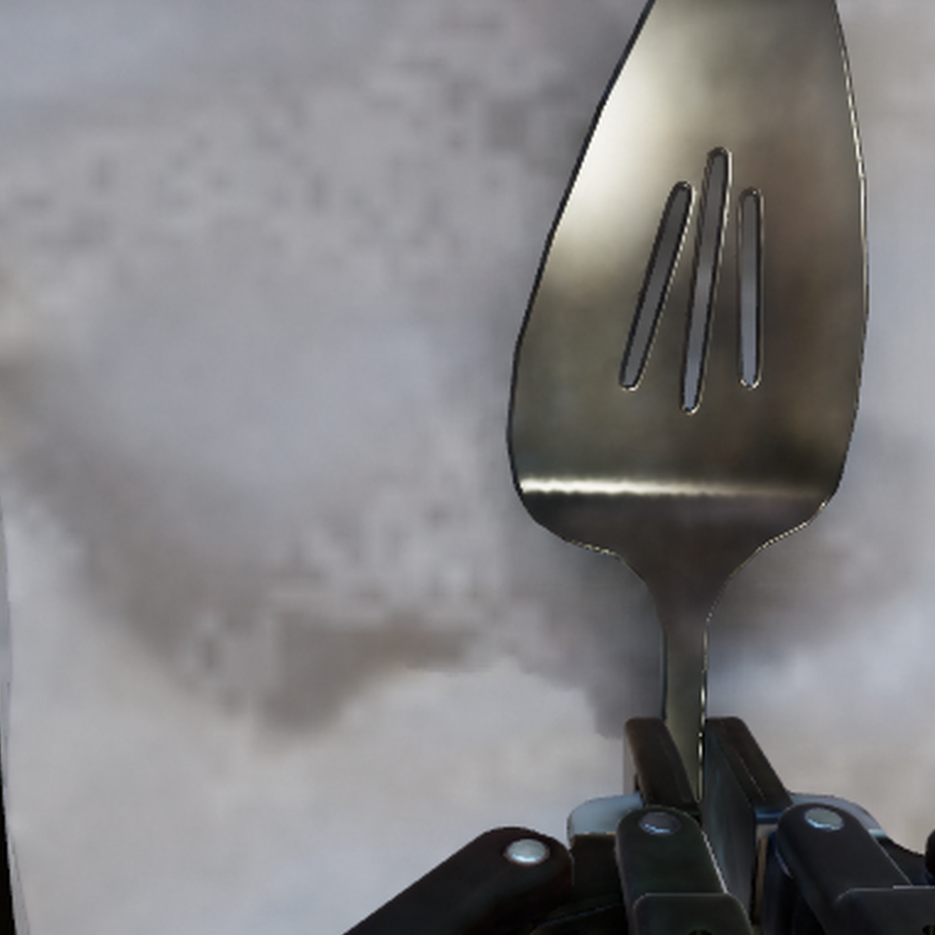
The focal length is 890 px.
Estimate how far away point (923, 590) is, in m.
0.18
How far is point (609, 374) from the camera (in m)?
0.15
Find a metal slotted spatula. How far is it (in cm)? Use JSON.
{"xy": [730, 45], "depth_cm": 12.8}
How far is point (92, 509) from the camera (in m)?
0.16
